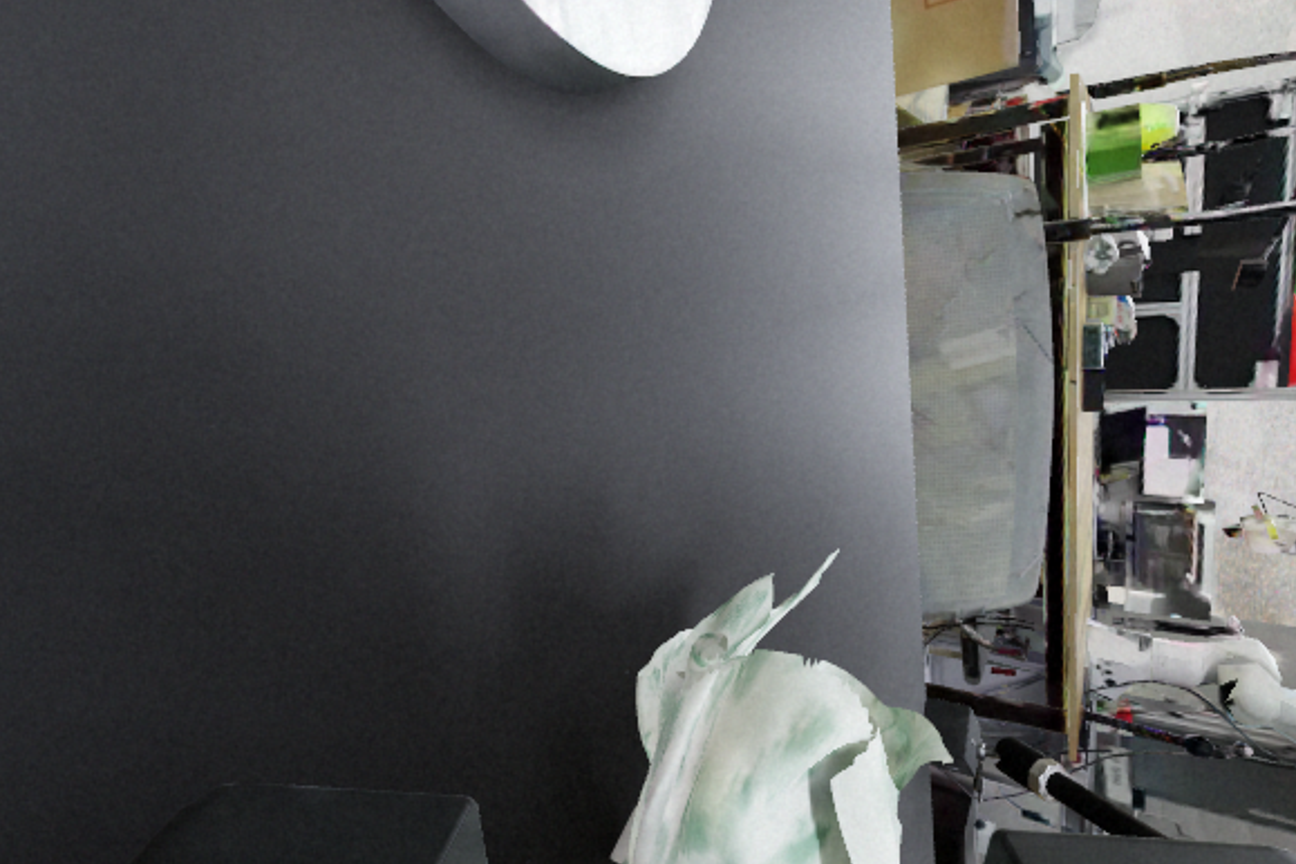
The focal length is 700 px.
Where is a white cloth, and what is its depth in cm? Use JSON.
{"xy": [802, 804], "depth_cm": 11.9}
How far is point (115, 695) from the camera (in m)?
0.12
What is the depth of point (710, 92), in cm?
28.0
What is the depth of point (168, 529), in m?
0.12
